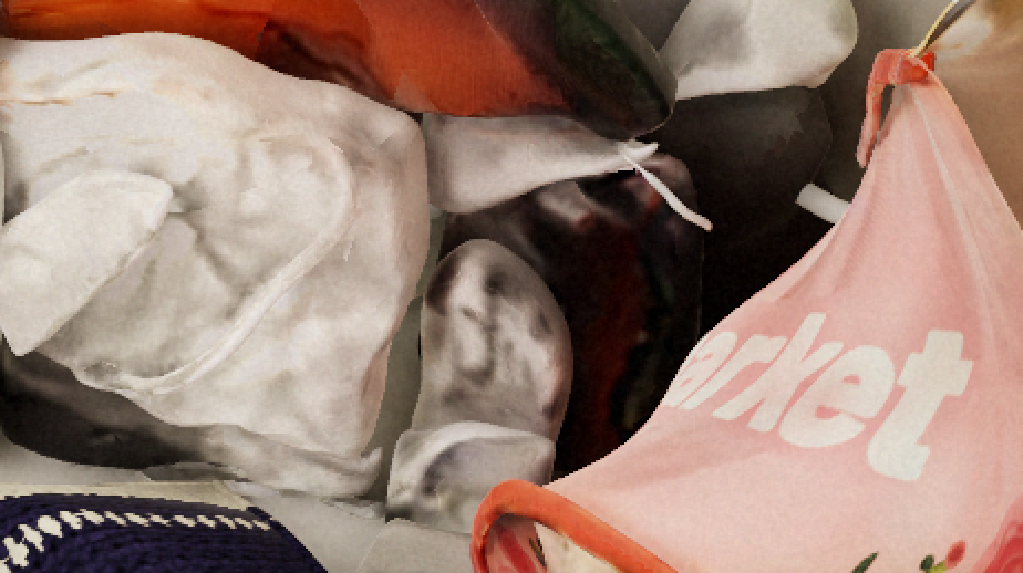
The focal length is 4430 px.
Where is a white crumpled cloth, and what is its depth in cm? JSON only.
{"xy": [207, 213], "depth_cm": 145.4}
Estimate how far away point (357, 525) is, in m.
1.51
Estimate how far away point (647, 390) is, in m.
1.50
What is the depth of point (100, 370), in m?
1.46
